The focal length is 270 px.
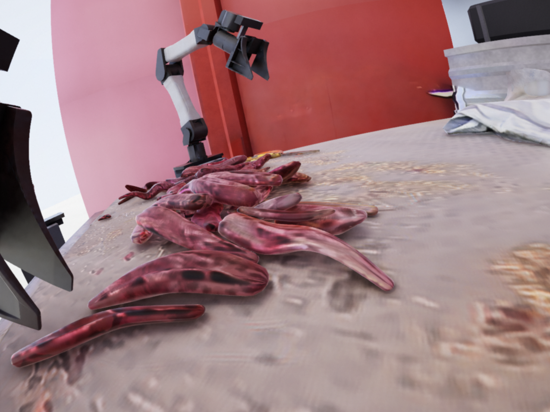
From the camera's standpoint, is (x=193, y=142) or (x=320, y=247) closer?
(x=320, y=247)

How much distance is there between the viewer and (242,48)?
63.7 cm

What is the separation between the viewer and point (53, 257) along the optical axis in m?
0.13

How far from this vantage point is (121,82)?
1548 mm

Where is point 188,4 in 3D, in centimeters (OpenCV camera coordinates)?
(-49.7, -115.5, 122.8)

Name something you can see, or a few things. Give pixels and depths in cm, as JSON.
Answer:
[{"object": "white sack", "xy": [524, 101], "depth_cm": 41.8}, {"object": "stray chili", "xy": [79, 333], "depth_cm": 10.5}, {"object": "dried red chili", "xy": [278, 238], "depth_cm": 17.9}]

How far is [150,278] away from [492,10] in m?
1.40

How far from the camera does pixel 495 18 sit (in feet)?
2.23

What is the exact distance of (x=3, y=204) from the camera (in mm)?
114

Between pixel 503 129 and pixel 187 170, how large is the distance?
25.47 inches

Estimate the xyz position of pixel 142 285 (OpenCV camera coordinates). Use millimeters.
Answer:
(-80, 47, 147)

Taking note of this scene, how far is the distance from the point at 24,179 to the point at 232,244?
0.15 m

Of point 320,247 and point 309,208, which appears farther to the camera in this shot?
point 309,208

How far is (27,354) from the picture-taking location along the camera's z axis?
0.09m

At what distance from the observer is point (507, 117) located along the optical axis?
41.3cm

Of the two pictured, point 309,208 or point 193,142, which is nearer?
point 309,208

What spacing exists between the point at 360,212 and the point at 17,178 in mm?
227

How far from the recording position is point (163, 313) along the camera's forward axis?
12.5 centimetres
